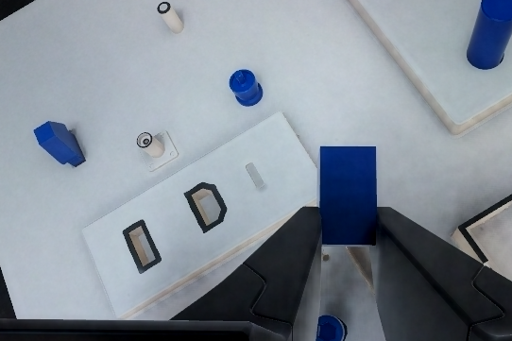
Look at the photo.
Is the blue upright cylinder seen at column 496, row 3 positioned less than 60 millimeters from the arm's fingertips? (yes/no) -> No
Lining up with the small blue cylinder seen at column 247, row 85 — what's the left/right and up/down move for the gripper? -> Left 37 millimeters, up 1 millimeter
Measure the gap from the fingertips to the small blue block seen at column 62, row 139. -> 189 millimeters
Is the small blue cylinder seen at column 247, row 85 still farther away than 60 millimeters along the line the tool tip is pointing? (yes/no) -> Yes
